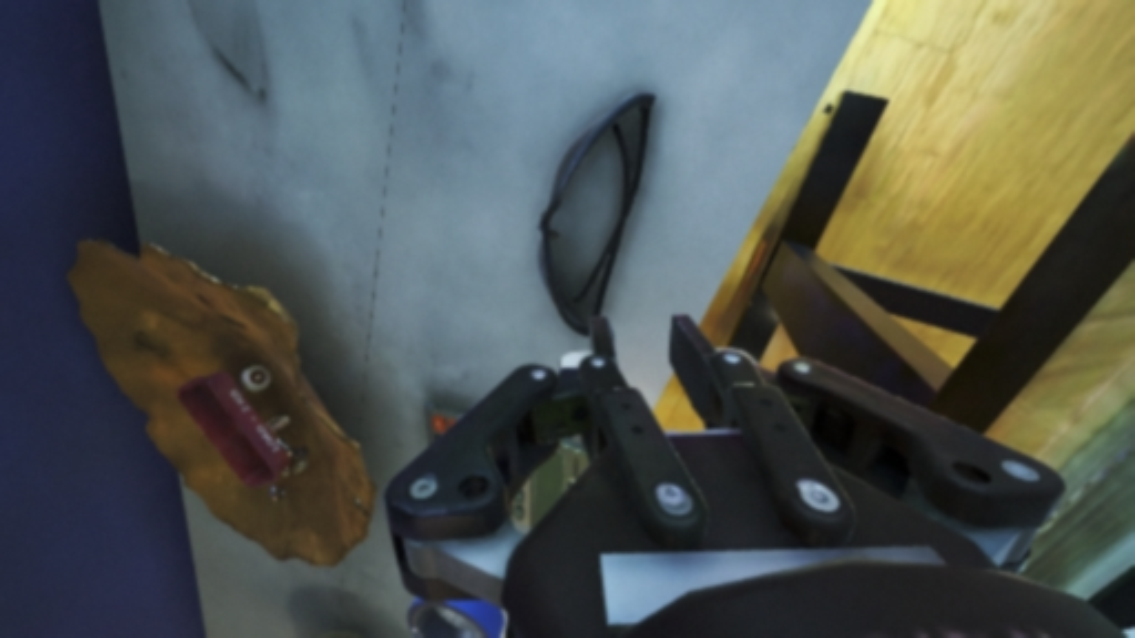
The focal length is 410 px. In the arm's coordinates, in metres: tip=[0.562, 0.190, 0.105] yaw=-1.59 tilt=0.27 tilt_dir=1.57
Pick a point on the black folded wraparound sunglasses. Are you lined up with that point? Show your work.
Black folded wraparound sunglasses: at (548, 278)
Spot straight below the gripper: (651, 276)
Gap right in the picture ≈ -0.052 m
Gap up in the picture ≈ 0.008 m
Picture right, in the arm's axes = (cos(yaw), sin(yaw)) = (cos(-1.59), sin(-1.59)) = (-0.019, -1.000)
Picture up, in the arm's axes = (-sin(yaw), cos(yaw)) = (1.000, -0.019)
Move = gap right · picture right + gap up · picture up = -0.052 · (-0.019, -1.000) + 0.008 · (1.000, -0.019) = (0.009, 0.052) m
Goal = tip + move = (0.562, 0.190) + (0.009, 0.052) = (0.571, 0.242) m
Length of the move = √(0.009² + 0.052²) = 0.053 m
Lined up (within 0.02 m)? 0.053 ≥ 0.02, so no
